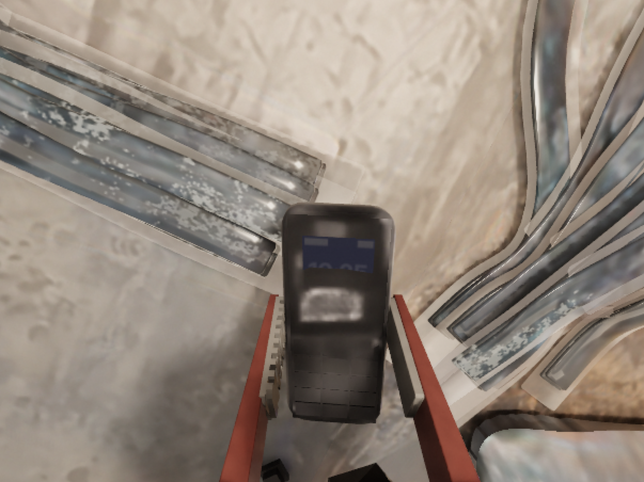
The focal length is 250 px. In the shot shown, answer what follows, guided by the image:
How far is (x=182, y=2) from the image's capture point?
0.14 m

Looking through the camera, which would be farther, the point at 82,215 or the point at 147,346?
the point at 147,346

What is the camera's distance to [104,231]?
0.554ft

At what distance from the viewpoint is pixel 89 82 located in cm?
13.9

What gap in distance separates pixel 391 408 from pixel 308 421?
0.224 ft

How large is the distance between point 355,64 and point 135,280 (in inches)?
8.29

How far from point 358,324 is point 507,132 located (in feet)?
0.56

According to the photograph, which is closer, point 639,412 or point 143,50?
point 143,50

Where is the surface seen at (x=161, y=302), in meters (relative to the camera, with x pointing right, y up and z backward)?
(-0.114, -0.042, -0.184)

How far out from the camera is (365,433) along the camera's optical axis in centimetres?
22.3

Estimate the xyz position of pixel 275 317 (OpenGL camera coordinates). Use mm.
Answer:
(-20, -31, -109)

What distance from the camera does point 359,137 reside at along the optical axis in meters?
0.17

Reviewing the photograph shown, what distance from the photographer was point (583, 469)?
0.18 m

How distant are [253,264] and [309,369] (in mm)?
75

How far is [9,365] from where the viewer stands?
18.5cm

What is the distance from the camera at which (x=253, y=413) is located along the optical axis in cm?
8.3
